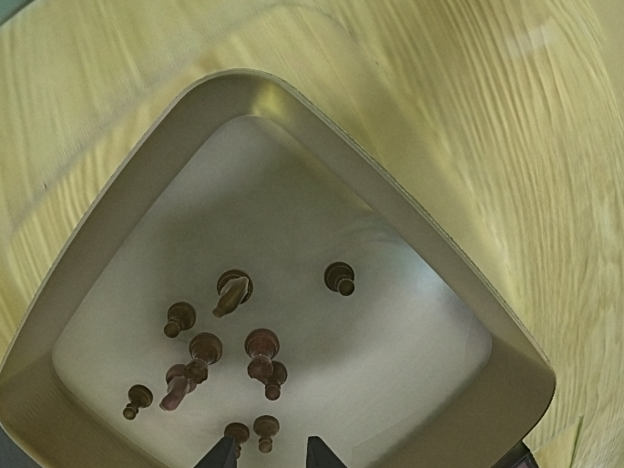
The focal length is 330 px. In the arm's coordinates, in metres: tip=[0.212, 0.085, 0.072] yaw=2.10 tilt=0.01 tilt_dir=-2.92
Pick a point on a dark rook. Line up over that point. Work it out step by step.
Dark rook: pixel (265, 342)
Going straight down, the gripper lands at: (272, 358)
Gap right in the picture ~ -0.003 m
Gap up in the picture ~ 0.010 m
Picture right, in the arm's axes = (cos(yaw), sin(yaw)) = (cos(2.10), sin(2.10)) = (-0.505, 0.863)
Picture up, in the arm's axes = (-sin(yaw), cos(yaw)) = (-0.863, -0.505)
Move = gap right * picture right + gap up * picture up = -0.003 * (-0.505, 0.863) + 0.010 * (-0.863, -0.505) = (-0.007, -0.008) m
Target = tip + move = (0.212, 0.085) + (-0.007, -0.008) = (0.205, 0.077) m
Distance to move = sqrt((-0.007)**2 + (-0.008)**2) = 0.011 m
Lined up before the move (within 0.02 m)? 0.011 < 0.02, so yes
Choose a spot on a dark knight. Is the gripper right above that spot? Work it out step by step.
Dark knight: pixel (177, 380)
Going straight down, the gripper lands at: (272, 358)
Gap right in the picture ~ -0.042 m
Gap up in the picture ~ -0.009 m
Picture right, in the arm's axes = (cos(yaw), sin(yaw)) = (cos(2.10), sin(2.10)) = (-0.505, 0.863)
Picture up, in the arm's axes = (-sin(yaw), cos(yaw)) = (-0.863, -0.505)
Move = gap right * picture right + gap up * picture up = -0.042 * (-0.505, 0.863) + (-0.009) * (-0.863, -0.505) = (0.029, -0.032) m
Target = tip + move = (0.212, 0.085) + (0.029, -0.032) = (0.241, 0.053) m
Distance to move = sqrt(0.029**2 + (-0.032)**2) = 0.043 m
Lined up (within 0.02 m)? 0.043 >= 0.02, so no
